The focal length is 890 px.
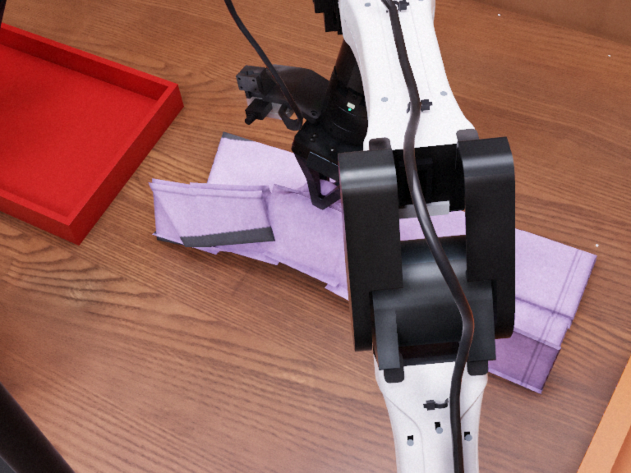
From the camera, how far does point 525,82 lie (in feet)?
3.413

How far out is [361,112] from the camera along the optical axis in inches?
27.92

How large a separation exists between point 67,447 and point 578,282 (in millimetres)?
517

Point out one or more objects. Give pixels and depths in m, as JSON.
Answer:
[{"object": "red container", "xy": [28, 128], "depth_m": 1.044}]

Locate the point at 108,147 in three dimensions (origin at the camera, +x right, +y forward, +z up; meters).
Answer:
(-0.239, 1.020, 0.103)

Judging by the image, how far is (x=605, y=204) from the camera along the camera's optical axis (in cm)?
94.0

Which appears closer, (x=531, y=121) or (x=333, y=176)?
(x=333, y=176)

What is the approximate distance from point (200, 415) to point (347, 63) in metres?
0.364

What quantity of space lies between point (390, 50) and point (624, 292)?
18.30 inches

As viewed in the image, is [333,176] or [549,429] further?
[549,429]

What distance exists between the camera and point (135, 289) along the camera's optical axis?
917mm

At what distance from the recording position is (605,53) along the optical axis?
105.7cm

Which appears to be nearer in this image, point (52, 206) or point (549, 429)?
point (549, 429)

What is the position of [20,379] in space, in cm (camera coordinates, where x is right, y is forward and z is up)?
(-29.1, 86.7, -14.2)

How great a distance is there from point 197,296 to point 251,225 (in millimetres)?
103

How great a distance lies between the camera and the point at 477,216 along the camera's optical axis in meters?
0.472

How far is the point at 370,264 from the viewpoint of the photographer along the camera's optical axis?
0.482 m

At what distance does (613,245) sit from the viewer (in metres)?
0.912
